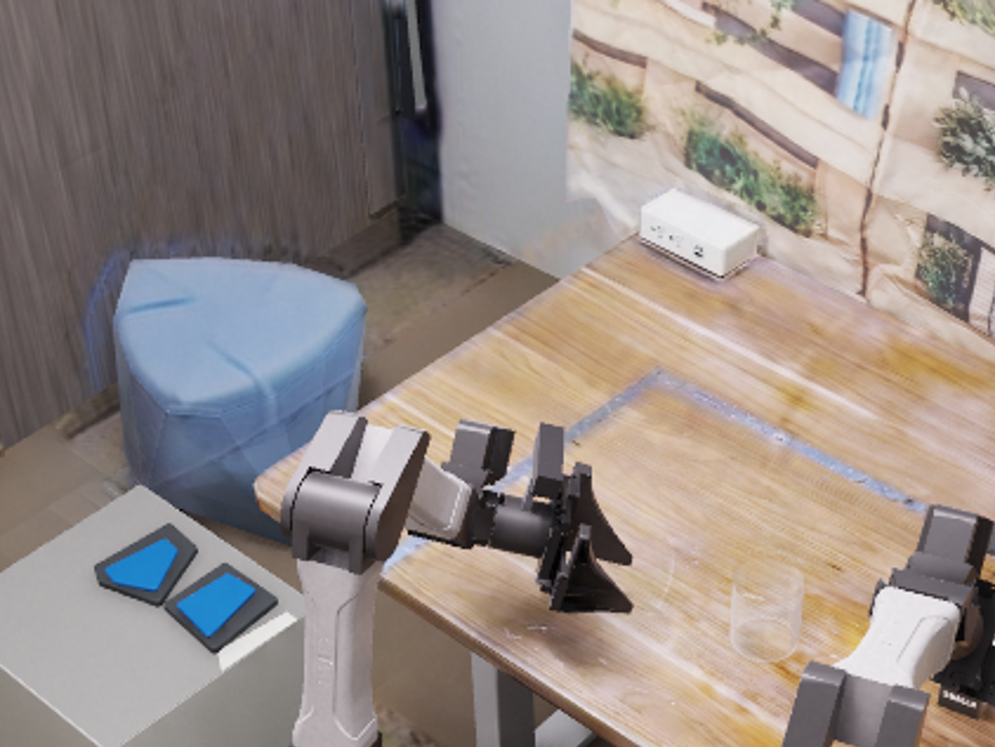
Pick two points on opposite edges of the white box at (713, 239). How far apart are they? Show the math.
Physical span ≈ 15.4 cm
Opposite edges: (645, 205), (752, 258)
Apparent span = √((752 - 645)² + (258 - 205)²) = 119 px
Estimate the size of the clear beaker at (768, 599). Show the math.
Physical span ≈ 11.4 cm
Opposite edges: (768, 549), (768, 662)
Apparent span = 662 - 549 = 113 px
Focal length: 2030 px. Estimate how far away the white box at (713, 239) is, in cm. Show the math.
Depth = focal length · physical span / apparent span = 2030 · 15.4 / 119 = 262.7 cm
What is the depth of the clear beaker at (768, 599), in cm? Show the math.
Depth = focal length · physical span / apparent span = 2030 · 11.4 / 113 = 204.8 cm
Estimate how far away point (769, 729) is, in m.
2.01
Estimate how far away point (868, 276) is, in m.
2.48
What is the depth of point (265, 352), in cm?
331.1
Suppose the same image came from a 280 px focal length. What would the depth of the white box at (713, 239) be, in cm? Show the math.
Depth = focal length · physical span / apparent span = 280 · 15.4 / 119 = 36.2 cm
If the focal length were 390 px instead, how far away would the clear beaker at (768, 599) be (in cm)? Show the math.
Depth = focal length · physical span / apparent span = 390 · 11.4 / 113 = 39.3 cm
